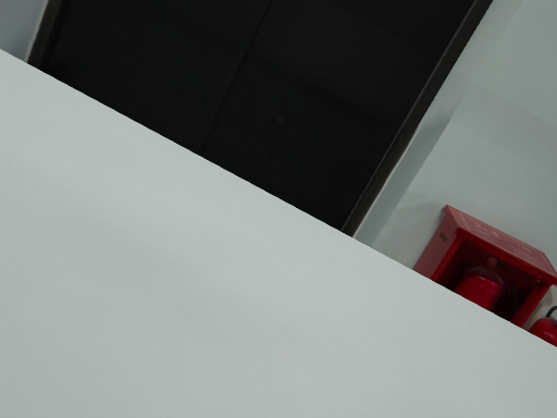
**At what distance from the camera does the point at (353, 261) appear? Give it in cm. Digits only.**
67.4

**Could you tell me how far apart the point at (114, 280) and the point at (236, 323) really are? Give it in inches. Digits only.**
3.7

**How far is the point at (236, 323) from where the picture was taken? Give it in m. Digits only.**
0.454

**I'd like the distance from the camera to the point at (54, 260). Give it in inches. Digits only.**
16.3

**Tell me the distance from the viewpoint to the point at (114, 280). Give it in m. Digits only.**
0.428

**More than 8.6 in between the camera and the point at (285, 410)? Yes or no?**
yes

